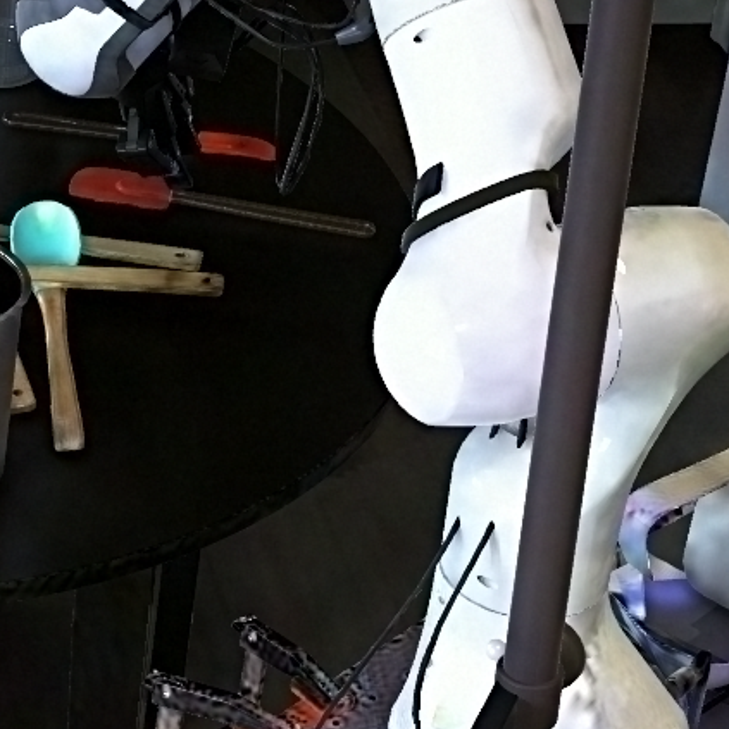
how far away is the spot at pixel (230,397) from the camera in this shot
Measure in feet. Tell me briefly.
8.3 feet.
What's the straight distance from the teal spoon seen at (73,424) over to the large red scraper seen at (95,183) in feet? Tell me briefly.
About 1.2 feet.
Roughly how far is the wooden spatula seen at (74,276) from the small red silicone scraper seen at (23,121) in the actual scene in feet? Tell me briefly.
Somewhere around 0.9 feet.
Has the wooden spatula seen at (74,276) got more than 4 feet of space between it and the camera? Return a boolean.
True
